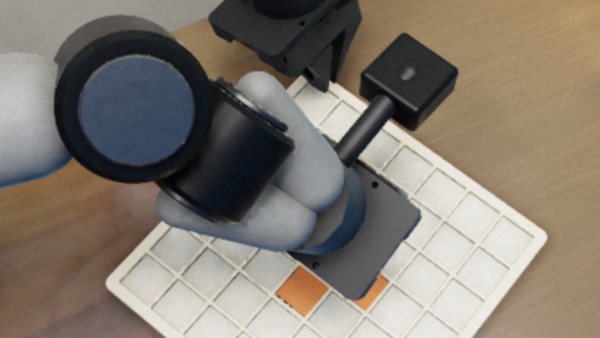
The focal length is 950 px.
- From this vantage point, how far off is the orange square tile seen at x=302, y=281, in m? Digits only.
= 0.643
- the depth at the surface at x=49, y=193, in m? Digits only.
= 0.688
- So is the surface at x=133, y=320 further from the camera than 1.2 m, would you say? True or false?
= false
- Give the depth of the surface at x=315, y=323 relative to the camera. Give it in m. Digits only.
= 0.635
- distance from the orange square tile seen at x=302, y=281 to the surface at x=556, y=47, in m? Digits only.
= 0.269
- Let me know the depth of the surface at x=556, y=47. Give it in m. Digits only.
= 0.718
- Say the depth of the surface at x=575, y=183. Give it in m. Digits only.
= 0.671
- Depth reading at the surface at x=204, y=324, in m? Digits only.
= 0.638
